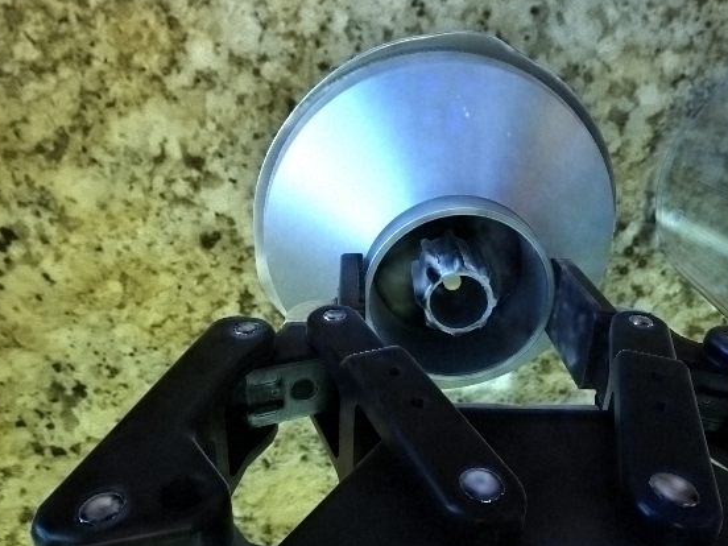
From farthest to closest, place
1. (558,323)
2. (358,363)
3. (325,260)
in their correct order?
1. (325,260)
2. (558,323)
3. (358,363)

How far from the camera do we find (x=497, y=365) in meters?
0.167

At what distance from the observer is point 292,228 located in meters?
0.186

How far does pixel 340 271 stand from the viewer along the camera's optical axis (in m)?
0.151

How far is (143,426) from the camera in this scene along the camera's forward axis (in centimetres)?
8.7

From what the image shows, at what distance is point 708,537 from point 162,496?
70mm

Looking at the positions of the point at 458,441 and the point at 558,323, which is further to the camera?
the point at 558,323

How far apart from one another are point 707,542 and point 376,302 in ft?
0.389

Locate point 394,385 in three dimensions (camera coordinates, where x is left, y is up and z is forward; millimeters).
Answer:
(-5, -18, 91)

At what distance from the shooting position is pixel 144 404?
0.302 ft

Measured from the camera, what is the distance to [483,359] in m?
0.172

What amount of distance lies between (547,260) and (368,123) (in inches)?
2.68

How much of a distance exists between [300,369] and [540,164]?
10.0 cm

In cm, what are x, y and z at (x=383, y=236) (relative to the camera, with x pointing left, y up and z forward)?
(-0.5, 1.0, 15.6)

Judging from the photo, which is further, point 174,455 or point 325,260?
point 325,260

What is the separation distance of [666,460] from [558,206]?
10.7cm

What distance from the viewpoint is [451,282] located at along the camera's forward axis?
169 millimetres

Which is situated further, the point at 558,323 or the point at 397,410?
the point at 558,323

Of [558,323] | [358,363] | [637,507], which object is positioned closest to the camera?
[637,507]

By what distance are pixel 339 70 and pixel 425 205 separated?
6.4 centimetres

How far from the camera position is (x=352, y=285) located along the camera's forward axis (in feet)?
0.461

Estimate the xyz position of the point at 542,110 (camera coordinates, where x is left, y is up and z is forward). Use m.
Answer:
(-0.057, 0.052, 0.175)

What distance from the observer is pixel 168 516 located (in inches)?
2.83
